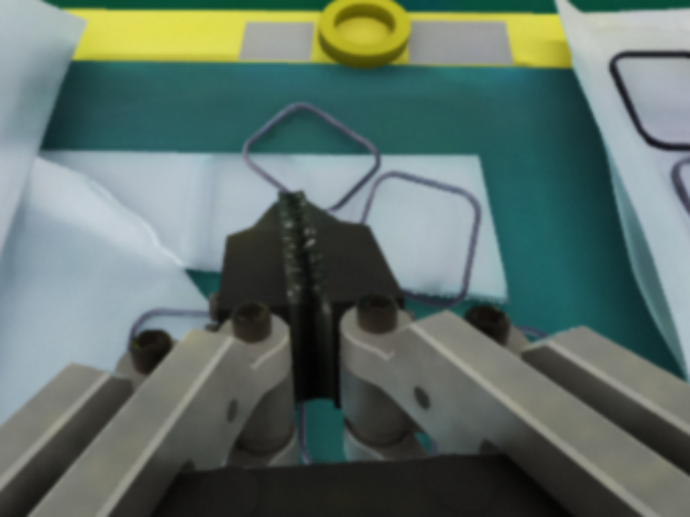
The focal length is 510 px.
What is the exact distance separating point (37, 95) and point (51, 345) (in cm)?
8.6

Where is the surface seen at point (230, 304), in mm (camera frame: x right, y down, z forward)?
(-18, 7, 77)

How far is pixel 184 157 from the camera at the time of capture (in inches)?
6.90

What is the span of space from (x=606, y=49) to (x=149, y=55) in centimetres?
17.9

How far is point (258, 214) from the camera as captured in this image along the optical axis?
16.9 cm

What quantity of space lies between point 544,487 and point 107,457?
0.036 meters

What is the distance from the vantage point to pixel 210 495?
0.047m

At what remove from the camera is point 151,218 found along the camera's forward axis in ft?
0.539

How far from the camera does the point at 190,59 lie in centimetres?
19.8

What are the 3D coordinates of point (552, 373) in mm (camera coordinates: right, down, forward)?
(20, 11, 58)

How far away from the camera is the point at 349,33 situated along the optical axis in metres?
0.211

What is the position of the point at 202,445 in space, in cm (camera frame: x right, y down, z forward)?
(-1.5, 1.8, 5.2)

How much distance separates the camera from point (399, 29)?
203 millimetres

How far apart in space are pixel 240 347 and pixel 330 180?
0.124 meters

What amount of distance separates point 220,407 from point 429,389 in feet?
0.074

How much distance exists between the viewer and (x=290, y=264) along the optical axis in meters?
0.083

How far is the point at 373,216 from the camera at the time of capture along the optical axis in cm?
17.2
